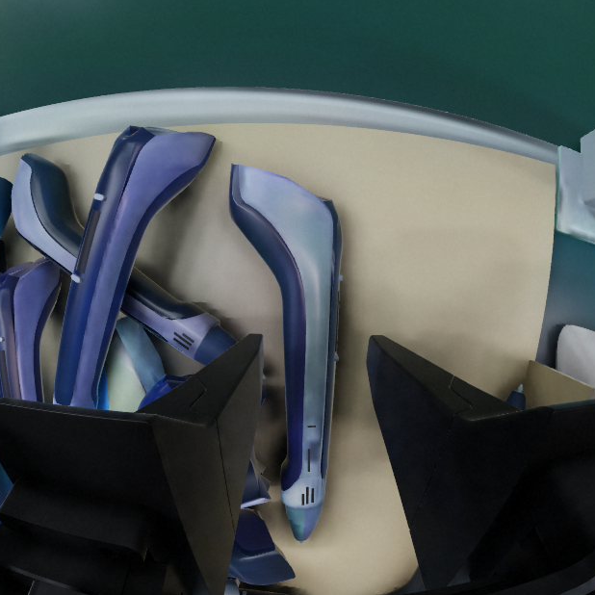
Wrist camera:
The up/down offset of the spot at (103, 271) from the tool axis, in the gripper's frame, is 2 cm up.
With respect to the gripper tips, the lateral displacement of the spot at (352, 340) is 2 cm right.
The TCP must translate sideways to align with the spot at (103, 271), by 8 cm left.
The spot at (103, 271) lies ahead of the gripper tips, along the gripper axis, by 3 cm.
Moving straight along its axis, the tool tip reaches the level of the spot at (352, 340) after 5 cm.
